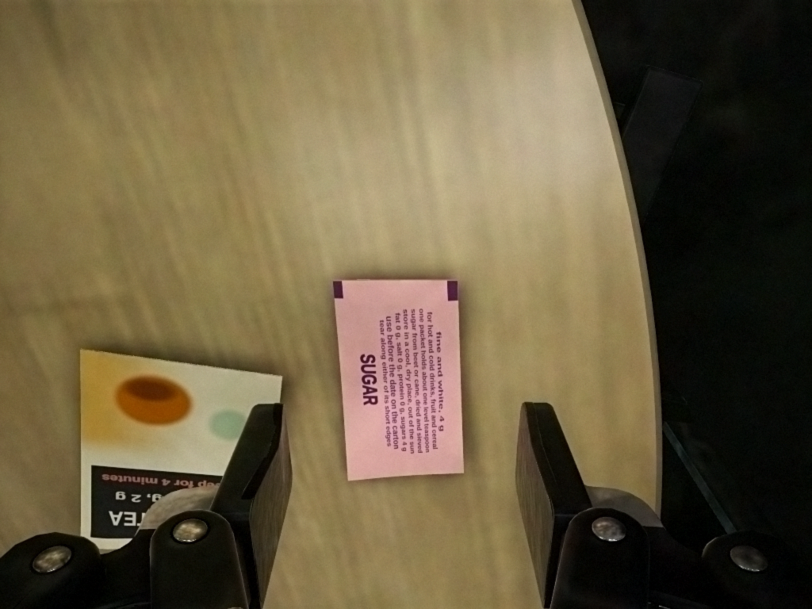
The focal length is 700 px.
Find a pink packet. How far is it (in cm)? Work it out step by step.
Pixel: (400, 361)
Endpoints: (341, 380), (460, 376)
Apparent span = √((460 - 341)² + (380 - 376)²) = 119 px
True span ≈ 3.4 cm
Distance = focal length · true span / apparent span = 700 · 3.4 / 119 = 20.0 cm
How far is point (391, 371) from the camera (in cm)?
19.6
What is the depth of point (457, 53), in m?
0.169
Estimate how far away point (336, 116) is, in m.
0.174
